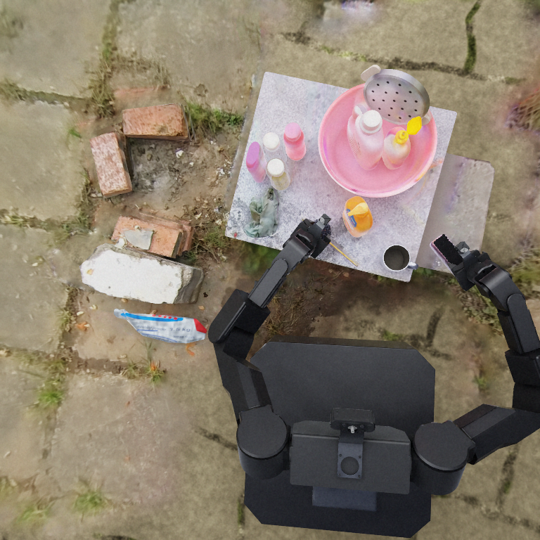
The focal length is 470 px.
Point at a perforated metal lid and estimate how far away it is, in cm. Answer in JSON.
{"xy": [396, 91], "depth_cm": 129.1}
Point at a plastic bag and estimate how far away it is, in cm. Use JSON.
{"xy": [190, 334], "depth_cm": 172.1}
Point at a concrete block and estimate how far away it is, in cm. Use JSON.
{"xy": [176, 287], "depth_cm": 167.2}
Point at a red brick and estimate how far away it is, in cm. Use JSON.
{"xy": [117, 173], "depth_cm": 181.7}
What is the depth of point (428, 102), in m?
1.28
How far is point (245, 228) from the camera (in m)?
1.56
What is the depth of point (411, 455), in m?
1.04
